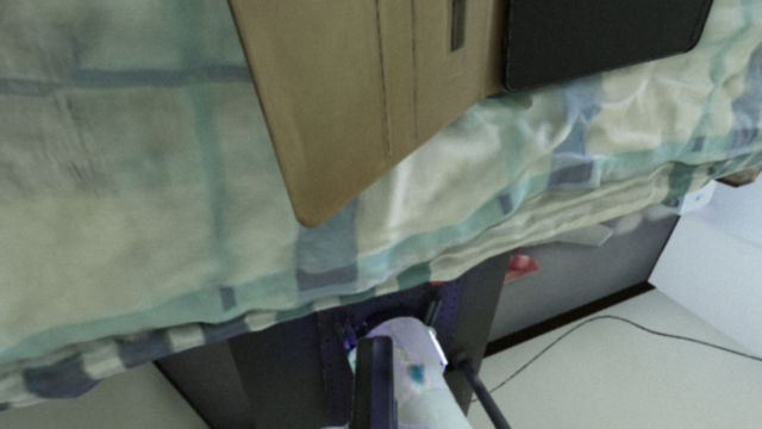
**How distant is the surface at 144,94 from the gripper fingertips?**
approximately 214 millimeters

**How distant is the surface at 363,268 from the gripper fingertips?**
approximately 207 millimeters

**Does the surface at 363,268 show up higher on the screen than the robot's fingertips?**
yes

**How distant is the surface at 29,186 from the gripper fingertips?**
approximately 254 millimeters

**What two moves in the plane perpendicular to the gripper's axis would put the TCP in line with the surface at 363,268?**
left: 15 millimeters and down: 112 millimeters

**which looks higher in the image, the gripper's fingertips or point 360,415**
the gripper's fingertips

